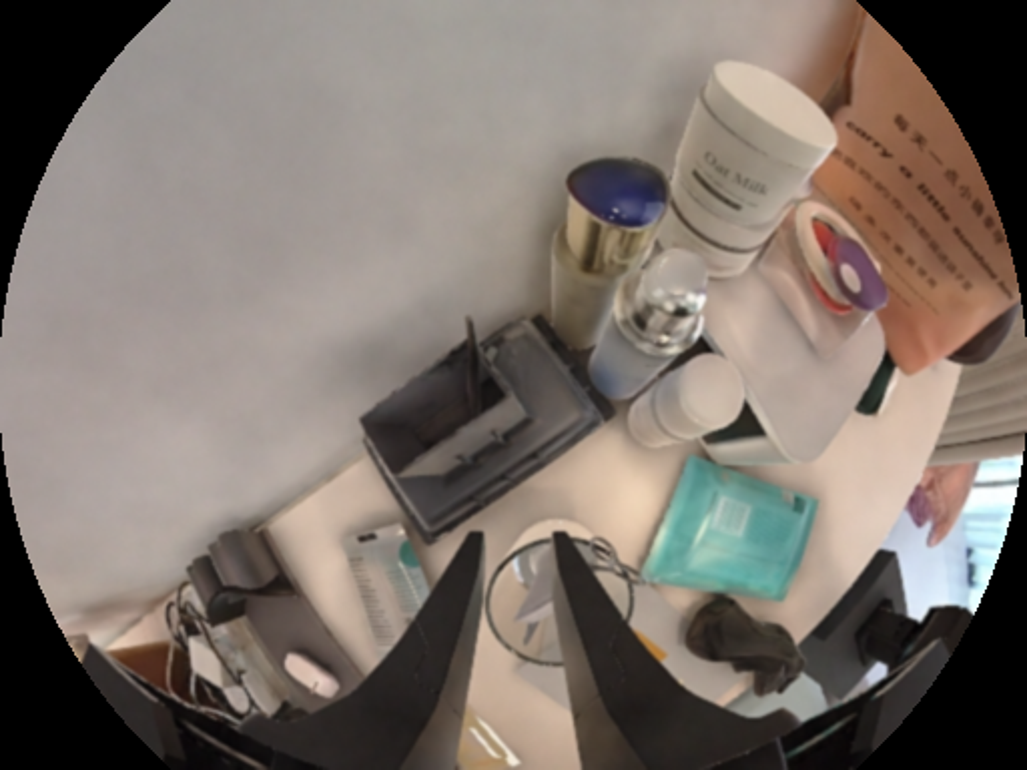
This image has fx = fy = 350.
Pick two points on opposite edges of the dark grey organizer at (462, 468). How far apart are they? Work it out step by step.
Real size: about 17.1 cm
Edges: (387, 486), (573, 355)
Size in pixels = sqrt((573 - 387)^2 + (486 - 355)^2) = 228 px
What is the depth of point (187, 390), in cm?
10.5
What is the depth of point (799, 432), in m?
0.154
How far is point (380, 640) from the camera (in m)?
0.229
